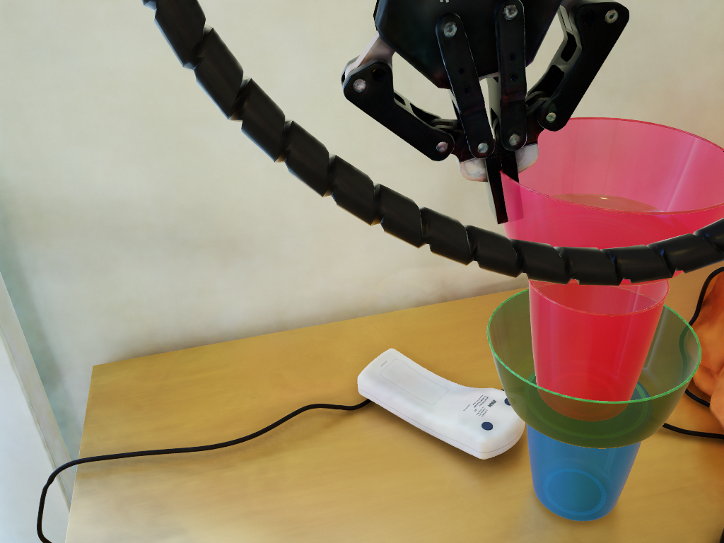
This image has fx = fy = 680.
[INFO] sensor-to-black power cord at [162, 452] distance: 51 cm
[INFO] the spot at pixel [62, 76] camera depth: 52 cm
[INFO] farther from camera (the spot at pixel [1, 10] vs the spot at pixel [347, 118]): The spot at pixel [347, 118]
